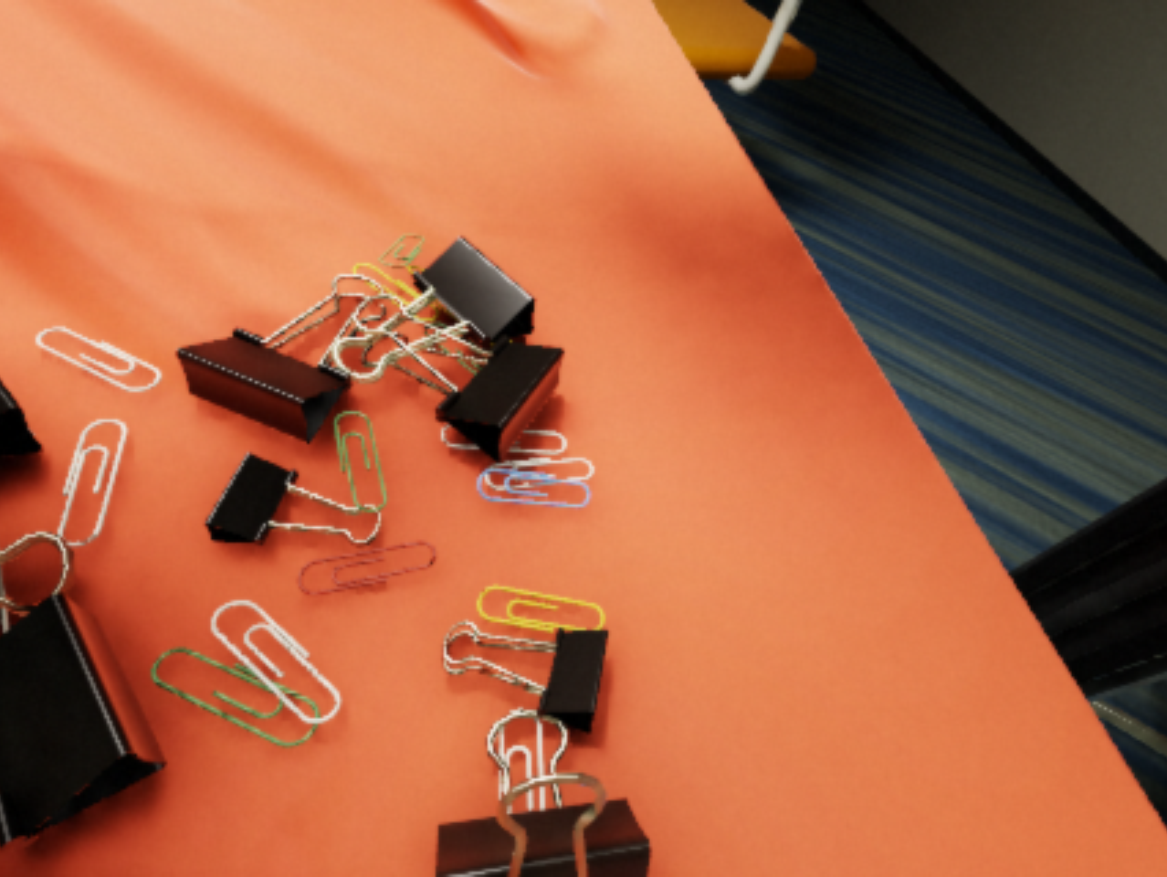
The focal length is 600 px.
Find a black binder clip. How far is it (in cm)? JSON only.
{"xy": [521, 371], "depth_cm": 15.1}
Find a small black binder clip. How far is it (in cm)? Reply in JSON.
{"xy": [250, 519], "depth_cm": 12.3}
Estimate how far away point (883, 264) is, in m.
1.724
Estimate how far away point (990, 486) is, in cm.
125.6
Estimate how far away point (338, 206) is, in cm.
19.9
